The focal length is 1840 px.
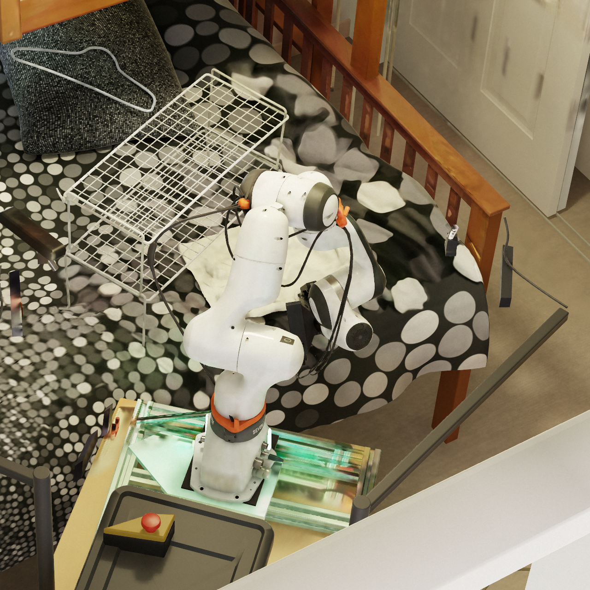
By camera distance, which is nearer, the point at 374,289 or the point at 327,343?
the point at 374,289

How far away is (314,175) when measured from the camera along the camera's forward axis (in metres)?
3.957

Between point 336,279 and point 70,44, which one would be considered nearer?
point 336,279

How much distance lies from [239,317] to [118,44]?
4.319 feet

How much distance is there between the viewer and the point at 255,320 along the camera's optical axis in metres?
4.467

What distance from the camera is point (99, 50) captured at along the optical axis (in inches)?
191.13

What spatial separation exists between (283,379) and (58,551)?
613 millimetres

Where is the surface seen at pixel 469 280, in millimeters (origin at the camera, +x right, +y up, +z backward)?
(444, 36, -4672)

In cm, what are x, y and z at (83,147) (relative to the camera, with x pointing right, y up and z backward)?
(-54.8, 38.2, -475.9)

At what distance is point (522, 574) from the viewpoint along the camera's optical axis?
490.5 centimetres

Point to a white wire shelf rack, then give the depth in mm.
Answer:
[80, 261], 4291 mm

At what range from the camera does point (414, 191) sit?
15.456 feet

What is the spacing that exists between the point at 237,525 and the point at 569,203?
249.7 cm

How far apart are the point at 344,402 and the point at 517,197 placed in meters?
1.579

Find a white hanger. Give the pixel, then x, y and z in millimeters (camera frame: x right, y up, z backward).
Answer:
[76, 80], at (-566, 554, -4756)

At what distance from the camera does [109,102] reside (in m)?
4.756

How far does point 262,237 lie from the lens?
3.784 m

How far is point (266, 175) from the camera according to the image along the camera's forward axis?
3883 mm

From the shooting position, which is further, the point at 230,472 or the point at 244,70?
the point at 244,70
